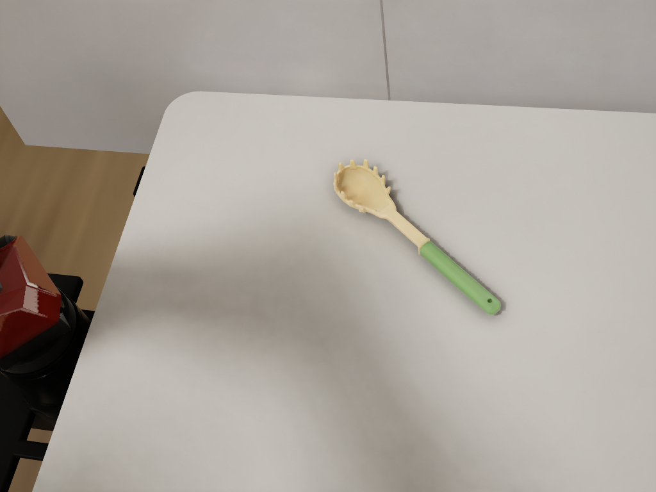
[request] Where along the depth axis is the spaghetti spoon seen at [360, 195], counting from the camera?
A. 70.1 cm
B. 37.8 cm
[reply] A
[request] Estimate the extra distance from the camera to pixel [377, 98] compared with pixel [639, 240].
A. 5.4 cm
B. 11.5 cm
[reply] B
[request] What's the depth of pixel [443, 167] in this frame?
A. 260.6 cm
B. 70.8 cm
C. 135.9 cm
[reply] B
[request] Which of these is closer to the viewer: pixel [519, 322] or pixel [29, 107]?
A. pixel [519, 322]
B. pixel [29, 107]
[reply] A
[request] If I'm looking through this camera, how far away is pixel [363, 77]?
A. 143.0 cm
B. 74.7 cm
[reply] B
[request] Checking: how far is pixel [544, 56] from my camera right now?
A. 68.6 cm
B. 118.2 cm
[reply] A
[request] Please compute the straight-line distance between pixel [544, 56] and the spaghetti spoon seen at [360, 195].
A. 31.9 cm
B. 18.1 cm
[reply] B
